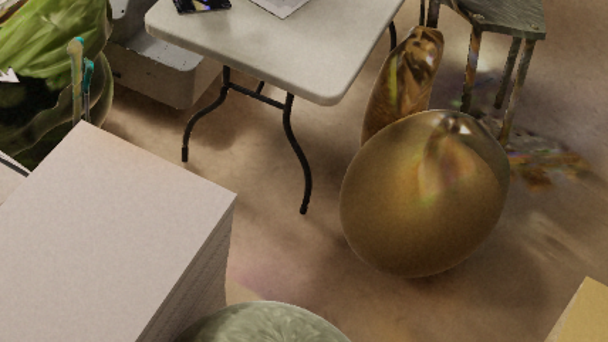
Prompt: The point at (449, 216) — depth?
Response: 2.71m

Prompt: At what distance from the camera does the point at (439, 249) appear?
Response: 2.76m

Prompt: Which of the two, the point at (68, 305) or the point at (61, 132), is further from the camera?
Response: the point at (61, 132)

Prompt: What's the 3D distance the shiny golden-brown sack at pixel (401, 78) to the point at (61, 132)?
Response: 1.07m

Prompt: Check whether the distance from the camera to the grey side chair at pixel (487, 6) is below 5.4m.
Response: yes

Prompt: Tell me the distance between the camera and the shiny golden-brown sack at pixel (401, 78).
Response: 2.86m

